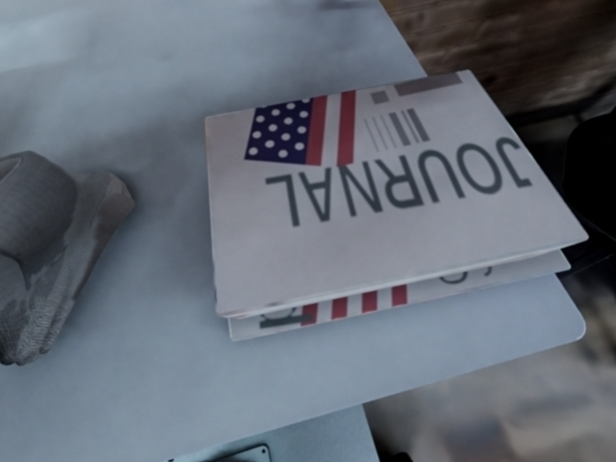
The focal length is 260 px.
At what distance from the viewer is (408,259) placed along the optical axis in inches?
4.74

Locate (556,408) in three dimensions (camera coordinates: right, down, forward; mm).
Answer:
(705, 498, 802)

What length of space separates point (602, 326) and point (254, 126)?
1247 mm

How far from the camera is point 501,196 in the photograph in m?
0.129

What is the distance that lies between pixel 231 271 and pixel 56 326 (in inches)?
5.13

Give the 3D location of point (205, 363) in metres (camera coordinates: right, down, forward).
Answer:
(-0.066, 0.083, 0.171)

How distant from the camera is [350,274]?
11.9 cm

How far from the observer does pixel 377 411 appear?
809 mm

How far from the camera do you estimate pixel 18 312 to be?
154 mm

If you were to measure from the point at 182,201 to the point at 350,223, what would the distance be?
15.0 centimetres

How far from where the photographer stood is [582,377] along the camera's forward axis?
82.4cm

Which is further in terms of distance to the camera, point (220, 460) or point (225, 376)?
point (220, 460)

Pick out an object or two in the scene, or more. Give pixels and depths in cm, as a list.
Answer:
- grey cloth (11, 239): 14.3 cm
- white printed book (483, 197): 12.9 cm

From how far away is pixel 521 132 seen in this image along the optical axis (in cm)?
111.9

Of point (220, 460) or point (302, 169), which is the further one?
point (220, 460)

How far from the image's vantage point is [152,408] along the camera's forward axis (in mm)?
164

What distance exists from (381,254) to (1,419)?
0.820ft
